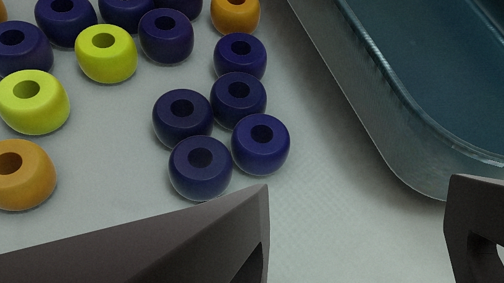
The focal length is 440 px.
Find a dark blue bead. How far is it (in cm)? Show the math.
Position in the image: (163, 36)
Edge pixels: (138, 36), (193, 36)
Span in pixels = 193 - 138 = 55 px
Real span ≈ 2.8 cm
Depth = focal length * real span / span in pixels = 440 * 2.8 / 55 = 22.4 cm
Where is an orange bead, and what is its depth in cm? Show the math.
Position in the image: (242, 5)
Edge pixels: (210, 10), (260, 9)
Span in pixels = sqrt((260 - 210)^2 + (10 - 9)^2) = 50 px
Real span ≈ 2.8 cm
Depth = focal length * real span / span in pixels = 440 * 2.8 / 50 = 24.6 cm
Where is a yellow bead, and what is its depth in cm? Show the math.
Position in the image: (35, 100)
Edge pixels: (33, 69), (33, 135)
Span in pixels = 135 - 69 = 66 px
Real span ≈ 3.0 cm
Depth = focal length * real span / span in pixels = 440 * 3.0 / 66 = 20.0 cm
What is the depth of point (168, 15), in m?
0.236
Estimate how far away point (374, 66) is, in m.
0.191
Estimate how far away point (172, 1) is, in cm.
24.4
